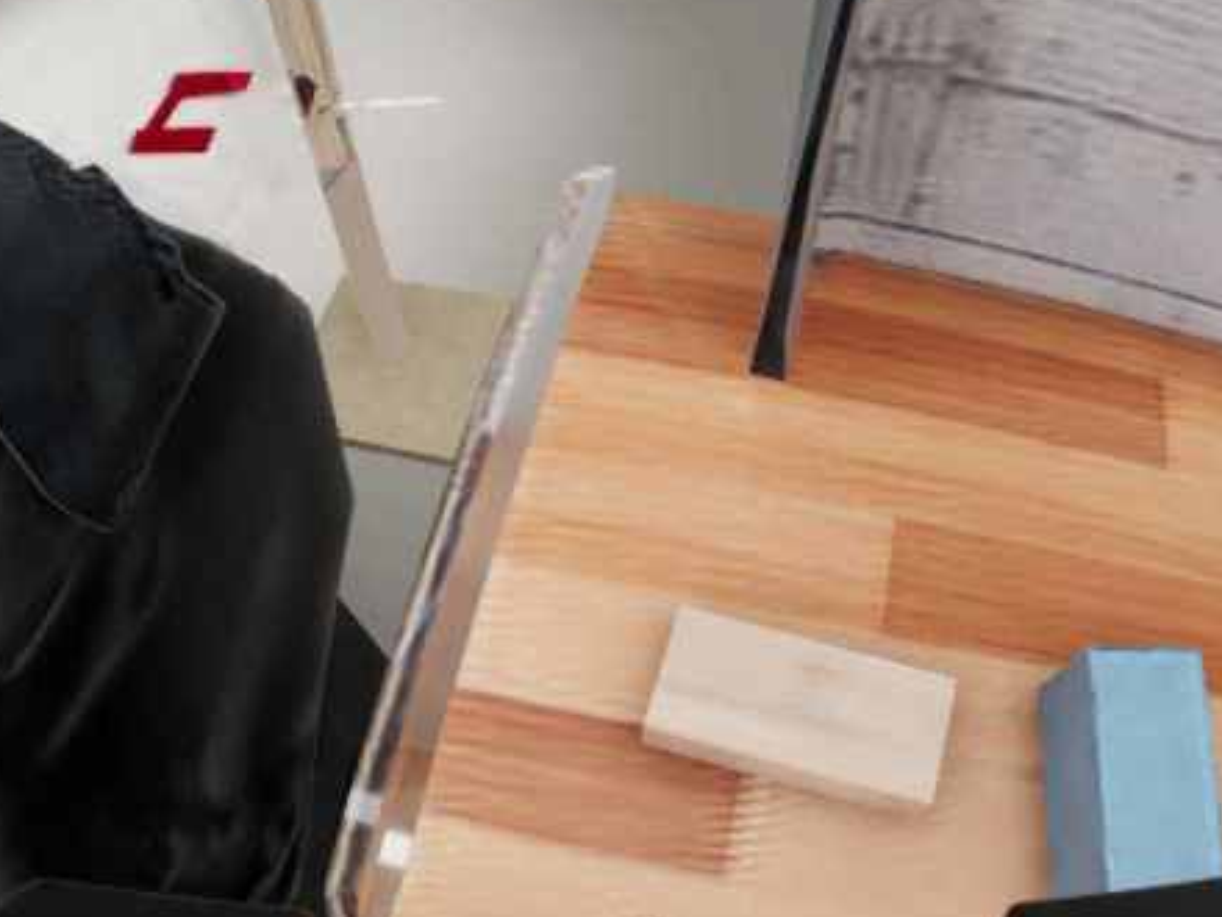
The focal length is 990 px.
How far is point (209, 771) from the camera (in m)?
0.36
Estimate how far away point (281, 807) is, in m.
0.43
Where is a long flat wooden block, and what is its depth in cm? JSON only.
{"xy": [867, 701], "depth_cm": 19.5}
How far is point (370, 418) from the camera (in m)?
0.85
